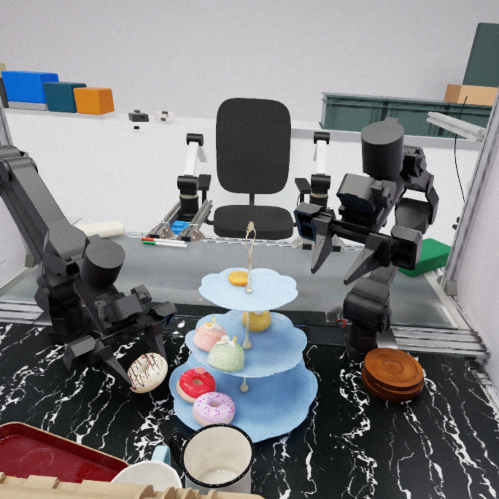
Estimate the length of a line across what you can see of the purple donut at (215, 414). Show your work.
Actual size: about 6.9 cm
Edges: (192, 411), (235, 405)
Size in the image = sqrt((235 - 192)^2 + (411 - 405)^2) = 43 px
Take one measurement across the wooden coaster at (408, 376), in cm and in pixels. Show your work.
Actual size: about 10.9 cm
Edges: (364, 359), (422, 379)
Size in the image = sqrt((422 - 364)^2 + (379 - 359)^2) = 61 px
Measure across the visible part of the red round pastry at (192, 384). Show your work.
Actual size: about 6.4 cm
Edges: (178, 392), (212, 375)
Size in the image = sqrt((212 - 178)^2 + (392 - 375)^2) = 38 px
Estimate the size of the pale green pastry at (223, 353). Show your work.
Actual size: about 5.1 cm
Edges: (209, 353), (243, 353)
Size in the image = 243 - 209 = 34 px
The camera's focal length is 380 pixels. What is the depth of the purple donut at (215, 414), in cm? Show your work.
Distance from the camera = focal length * actual size / size in the image = 380 * 6.9 / 43 = 61.0 cm
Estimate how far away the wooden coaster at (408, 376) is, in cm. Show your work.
Distance from the camera = focal length * actual size / size in the image = 380 * 10.9 / 61 = 67.9 cm
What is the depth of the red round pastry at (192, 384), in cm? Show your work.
Distance from the camera = focal length * actual size / size in the image = 380 * 6.4 / 38 = 64.0 cm
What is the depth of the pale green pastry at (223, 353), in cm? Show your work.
Distance from the camera = focal length * actual size / size in the image = 380 * 5.1 / 34 = 57.0 cm
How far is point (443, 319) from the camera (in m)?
0.958
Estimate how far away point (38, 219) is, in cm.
65.9
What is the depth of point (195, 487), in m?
0.451
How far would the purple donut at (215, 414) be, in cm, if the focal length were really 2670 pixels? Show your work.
Distance from the camera = focal length * actual size / size in the image = 2670 * 6.9 / 43 = 428.4 cm
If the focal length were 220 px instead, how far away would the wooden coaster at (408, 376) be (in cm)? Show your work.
Distance from the camera = focal length * actual size / size in the image = 220 * 10.9 / 61 = 39.3 cm
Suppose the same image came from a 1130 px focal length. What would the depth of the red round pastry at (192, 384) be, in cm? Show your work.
Distance from the camera = focal length * actual size / size in the image = 1130 * 6.4 / 38 = 190.3 cm
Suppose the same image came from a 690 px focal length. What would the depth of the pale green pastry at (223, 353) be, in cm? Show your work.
Distance from the camera = focal length * actual size / size in the image = 690 * 5.1 / 34 = 103.5 cm
